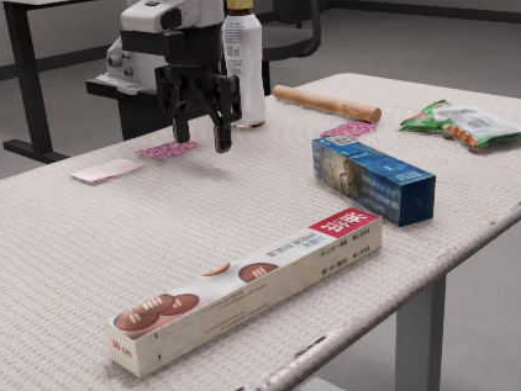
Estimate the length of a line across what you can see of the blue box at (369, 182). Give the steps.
Physical size ≈ 7.1 cm
Opposite edges: (360, 205), (383, 153)
Size in pixels = √((383 - 360)² + (205 - 153)²) = 57 px
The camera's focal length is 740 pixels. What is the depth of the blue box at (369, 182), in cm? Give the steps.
Distance from the camera = focal length · physical size / size in pixels = 740 · 7.1 / 57 = 92.2 cm
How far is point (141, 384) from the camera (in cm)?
57.5
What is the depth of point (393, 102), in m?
1.29
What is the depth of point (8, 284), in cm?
73.2
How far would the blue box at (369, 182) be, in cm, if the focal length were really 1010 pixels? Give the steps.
Distance from the camera = focal length · physical size / size in pixels = 1010 · 7.1 / 57 = 125.8 cm
